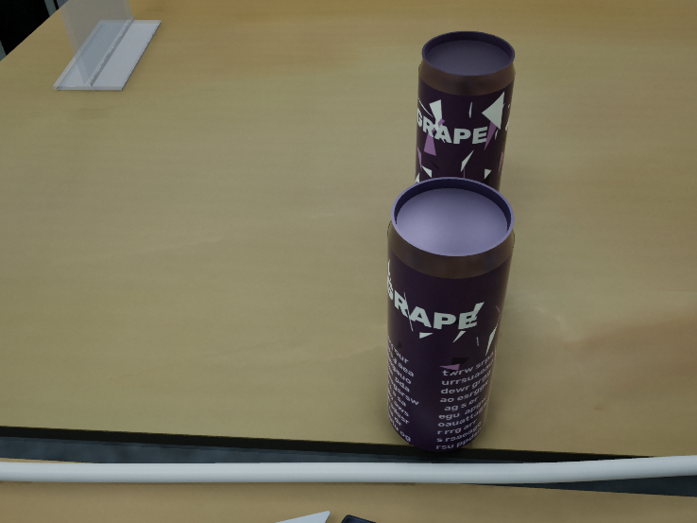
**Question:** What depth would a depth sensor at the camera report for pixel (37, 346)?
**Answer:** Around 41.0 centimetres

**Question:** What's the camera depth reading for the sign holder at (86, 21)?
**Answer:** Around 59.8 centimetres

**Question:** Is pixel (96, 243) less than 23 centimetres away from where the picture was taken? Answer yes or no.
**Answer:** No

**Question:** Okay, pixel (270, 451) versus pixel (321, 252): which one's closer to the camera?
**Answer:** Pixel (270, 451)

